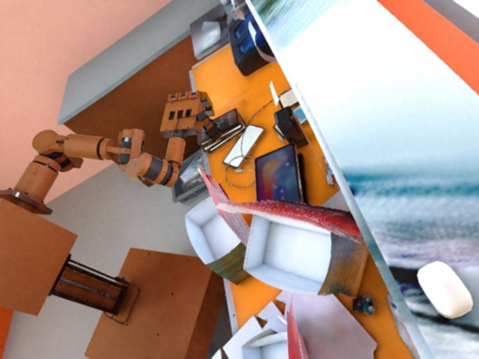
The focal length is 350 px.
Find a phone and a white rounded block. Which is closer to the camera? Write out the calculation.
Phone: at (253, 134), depth ≈ 120.1 cm
White rounded block: at (449, 295), depth ≈ 39.0 cm
Depths: 39.0 < 120.1
Answer: white rounded block
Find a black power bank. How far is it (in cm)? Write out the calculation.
Position in the image: (288, 127)
Edge pixels: (282, 133), (299, 123)
Size in pixels = √((299 - 282)² + (133 - 123)²) = 20 px
True size ≈ 6.1 cm
Distance = focal length × true size / size in pixels = 350 × 6.1 / 20 = 106.8 cm
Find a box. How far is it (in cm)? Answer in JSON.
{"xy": [217, 232], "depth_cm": 95.6}
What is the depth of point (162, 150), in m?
2.52
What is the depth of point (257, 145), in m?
1.18
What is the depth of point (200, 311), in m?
1.59
